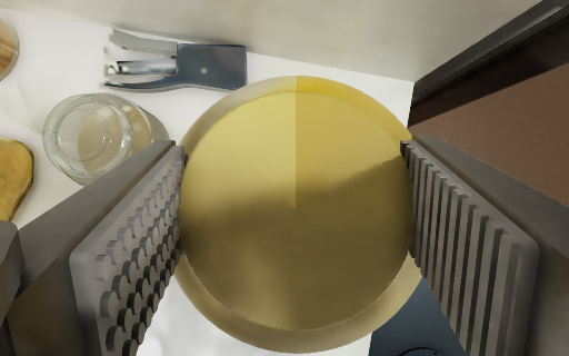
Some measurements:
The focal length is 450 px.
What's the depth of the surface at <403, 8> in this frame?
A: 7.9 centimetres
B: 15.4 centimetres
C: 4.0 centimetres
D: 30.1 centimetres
D

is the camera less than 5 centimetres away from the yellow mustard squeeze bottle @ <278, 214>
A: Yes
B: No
B

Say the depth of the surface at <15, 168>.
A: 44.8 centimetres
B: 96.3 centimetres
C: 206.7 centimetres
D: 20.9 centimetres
A

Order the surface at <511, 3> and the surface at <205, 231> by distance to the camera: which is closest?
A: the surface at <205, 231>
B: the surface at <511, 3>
A

